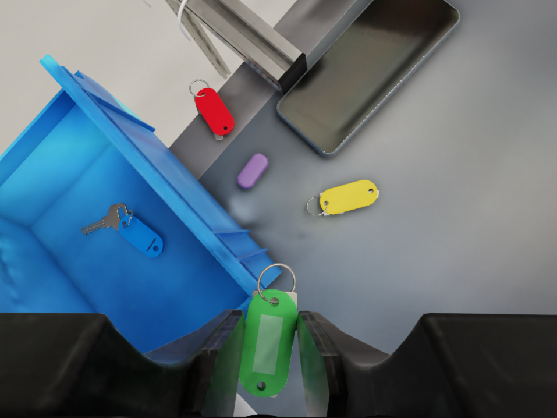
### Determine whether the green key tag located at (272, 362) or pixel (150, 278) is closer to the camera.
the green key tag located at (272, 362)

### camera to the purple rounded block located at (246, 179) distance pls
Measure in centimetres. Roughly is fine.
30 cm

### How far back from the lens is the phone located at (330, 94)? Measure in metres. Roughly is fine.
0.29 m

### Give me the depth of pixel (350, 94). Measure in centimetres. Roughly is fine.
29 cm

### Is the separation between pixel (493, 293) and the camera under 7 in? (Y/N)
N

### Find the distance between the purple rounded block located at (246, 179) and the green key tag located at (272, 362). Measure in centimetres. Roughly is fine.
18 cm

